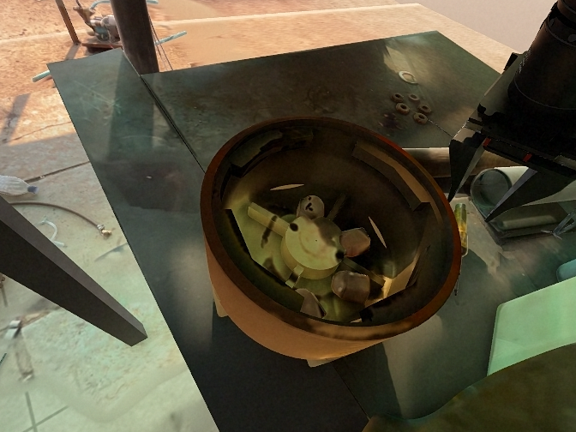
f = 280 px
Does the camera see the cap nut at pixel 351,291 from a shorter distance than pixel 311,184?
[A] Yes [B] No
Answer: A
I'd like the distance from the camera to pixel 554,226.
[A] 0.207 metres [B] 0.317 metres [C] 0.135 metres
Answer: B
How far back from the lens is pixel 348,327?
[A] 0.153 metres [B] 0.223 metres [C] 0.105 metres [D] 0.072 metres
Answer: C
If I drew a straight line from the cap nut at pixel 351,291 to pixel 554,226, how long would it be?
[A] 0.075 metres [B] 0.155 metres [C] 0.657 metres [D] 0.319 metres
Answer: D
Compare pixel 489,132 with pixel 500,165: which one is closer to the camera?
[A] pixel 489,132 [B] pixel 500,165
Answer: A
Depth-wise, pixel 513,179 or pixel 227,223: which comes first?
[A] pixel 227,223 [B] pixel 513,179
Answer: A
